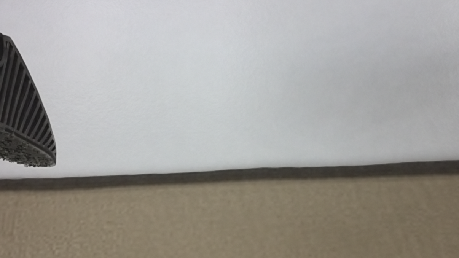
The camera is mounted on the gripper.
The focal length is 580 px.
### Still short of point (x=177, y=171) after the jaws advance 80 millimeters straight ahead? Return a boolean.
True

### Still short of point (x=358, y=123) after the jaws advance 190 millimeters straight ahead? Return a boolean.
False

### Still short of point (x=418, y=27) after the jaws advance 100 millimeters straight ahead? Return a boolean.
True

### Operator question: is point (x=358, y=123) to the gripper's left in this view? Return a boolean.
False

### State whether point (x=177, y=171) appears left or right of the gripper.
Right

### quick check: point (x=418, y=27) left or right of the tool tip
Right

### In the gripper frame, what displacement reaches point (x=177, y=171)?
Right by 14 millimeters; up by 27 millimeters; forward by 137 millimeters

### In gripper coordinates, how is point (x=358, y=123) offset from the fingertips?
Right by 119 millimeters; up by 55 millimeters; forward by 145 millimeters

